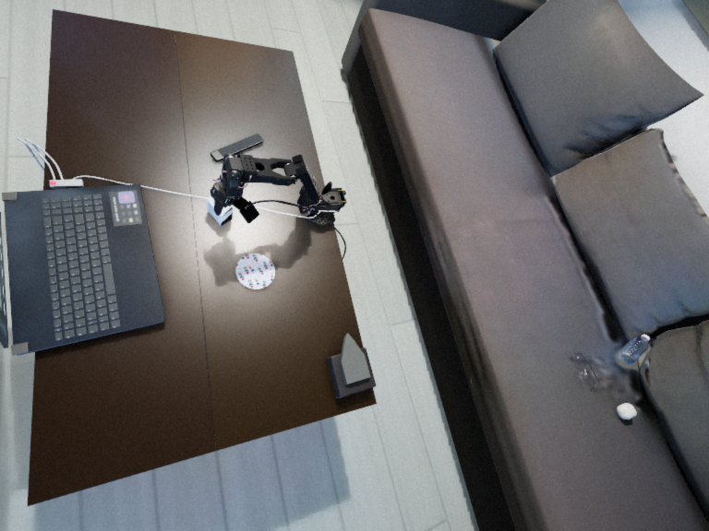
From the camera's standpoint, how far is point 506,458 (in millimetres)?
1014

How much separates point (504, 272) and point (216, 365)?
3.164 feet

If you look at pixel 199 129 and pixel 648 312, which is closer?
pixel 199 129

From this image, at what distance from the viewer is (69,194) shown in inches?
30.75

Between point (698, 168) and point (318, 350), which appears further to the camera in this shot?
point (698, 168)

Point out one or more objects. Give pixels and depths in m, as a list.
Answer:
- laptop (82,279): 0.729 m
- light grey pointed slab (354,363): 0.843 m
- remote control (234,149): 0.991 m

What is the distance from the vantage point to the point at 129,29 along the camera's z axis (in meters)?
1.028

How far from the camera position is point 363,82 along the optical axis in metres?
1.671

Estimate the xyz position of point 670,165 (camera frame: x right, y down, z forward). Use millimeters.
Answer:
(1171, -371, 1263)

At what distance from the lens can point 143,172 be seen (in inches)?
34.75

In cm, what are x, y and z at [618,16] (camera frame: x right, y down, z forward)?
(106.3, -100.7, 137.5)

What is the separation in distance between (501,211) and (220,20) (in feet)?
5.455

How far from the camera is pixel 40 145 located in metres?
1.194

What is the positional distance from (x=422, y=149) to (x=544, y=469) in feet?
3.635

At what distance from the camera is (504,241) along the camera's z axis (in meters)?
1.257

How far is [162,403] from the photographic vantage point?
0.717m

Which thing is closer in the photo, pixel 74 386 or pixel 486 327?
pixel 74 386

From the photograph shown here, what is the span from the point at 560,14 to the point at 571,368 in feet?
4.855
